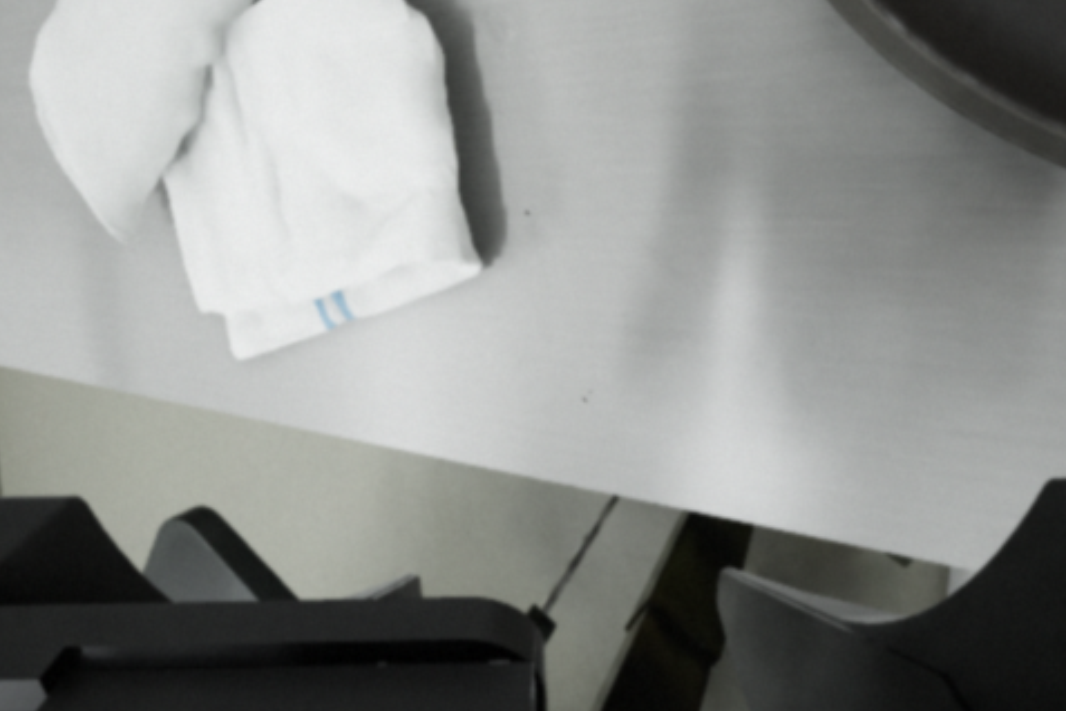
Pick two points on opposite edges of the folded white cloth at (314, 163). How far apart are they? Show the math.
Actual span ~ 15.0 cm
Endpoints: (258, 2), (367, 314)
Span in pixels = sqrt((367 - 258)**2 + (314 - 2)**2) = 330 px
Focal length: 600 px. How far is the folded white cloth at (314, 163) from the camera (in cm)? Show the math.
Depth = focal length * actual span / span in pixels = 600 * 15.0 / 330 = 27.3 cm
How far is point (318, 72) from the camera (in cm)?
24.4
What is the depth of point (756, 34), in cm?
21.4
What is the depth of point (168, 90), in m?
0.28
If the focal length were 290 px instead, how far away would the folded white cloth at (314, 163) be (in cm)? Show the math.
Depth = focal length * actual span / span in pixels = 290 * 15.0 / 330 = 13.2 cm
